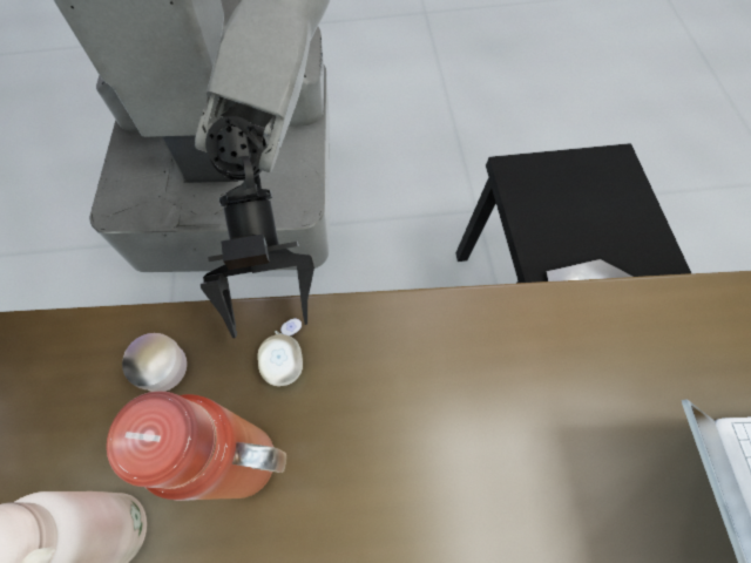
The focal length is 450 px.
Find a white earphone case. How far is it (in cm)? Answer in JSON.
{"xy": [273, 360], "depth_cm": 56.9}
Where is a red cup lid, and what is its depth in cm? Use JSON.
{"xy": [178, 436], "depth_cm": 29.9}
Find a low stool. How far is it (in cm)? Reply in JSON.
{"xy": [620, 222], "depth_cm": 75.7}
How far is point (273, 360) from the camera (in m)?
0.569
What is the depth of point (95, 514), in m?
0.423
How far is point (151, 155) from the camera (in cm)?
101.7
